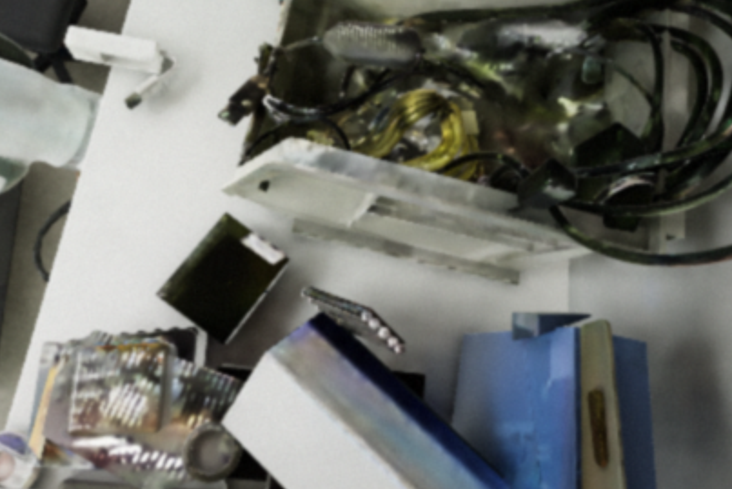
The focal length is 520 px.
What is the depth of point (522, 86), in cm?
38.6
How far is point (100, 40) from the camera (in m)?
0.416
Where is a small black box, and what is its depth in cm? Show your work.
Pixel: (222, 268)
Opposite edges: (190, 320), (256, 234)
Size in pixels = √((256 − 190)² + (320 − 234)²) = 108 px
Real size ≈ 7.8 cm
Distance from the camera = focal length × real size / size in pixels = 520 × 7.8 / 108 = 37.6 cm
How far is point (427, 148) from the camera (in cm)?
37.9
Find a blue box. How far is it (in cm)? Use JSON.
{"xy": [563, 480], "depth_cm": 25.9}
